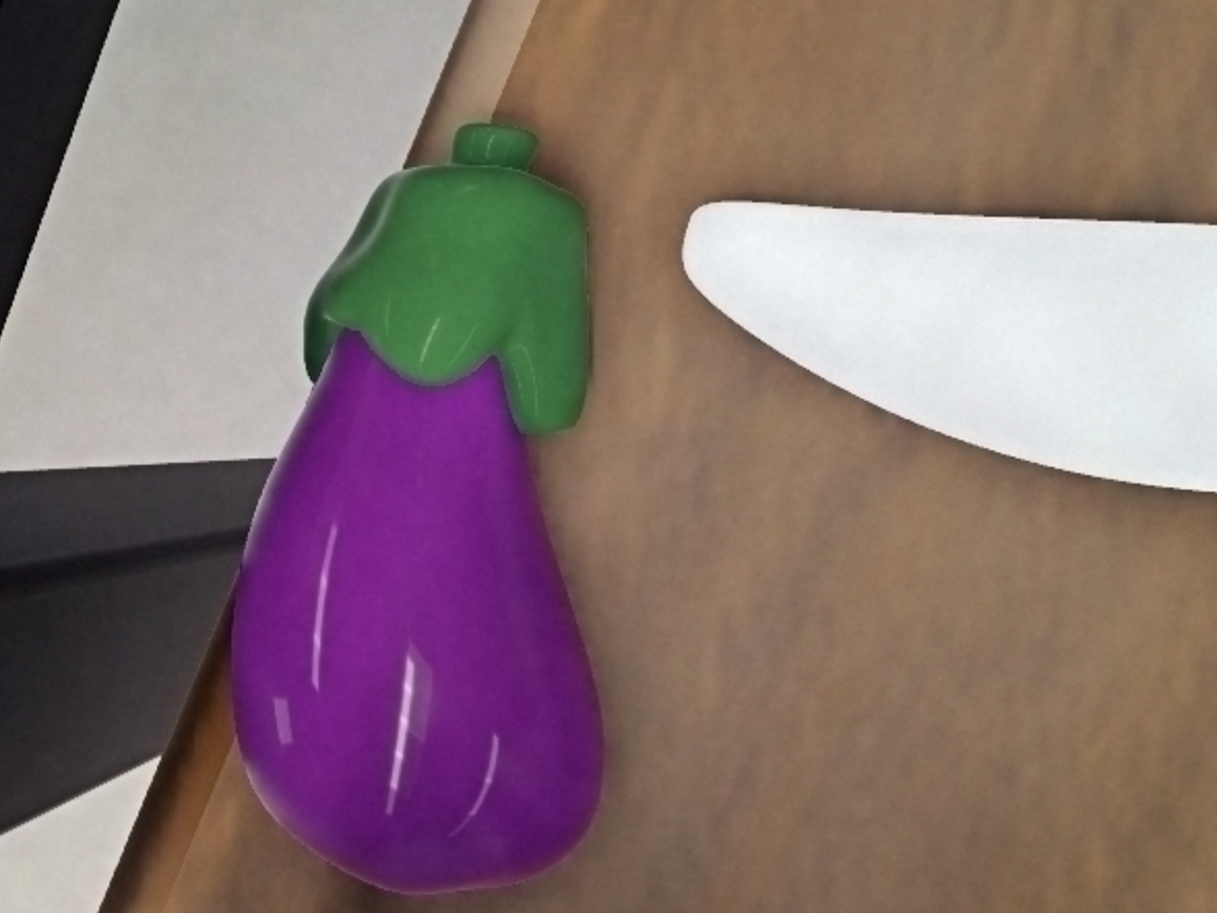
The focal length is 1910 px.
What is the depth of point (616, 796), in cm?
19.9
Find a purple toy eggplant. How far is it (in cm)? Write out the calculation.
Pixel: (395, 509)
Edge pixels: (400, 171), (424, 894)
Span in pixels = √((424 − 400)² + (894 − 171)²) = 723 px
True span ≈ 7.0 cm
Depth = focal length × true span ÷ span in pixels = 1910 × 7.0 ÷ 723 = 18.5 cm
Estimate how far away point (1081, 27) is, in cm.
18.7
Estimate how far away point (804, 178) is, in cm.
19.2
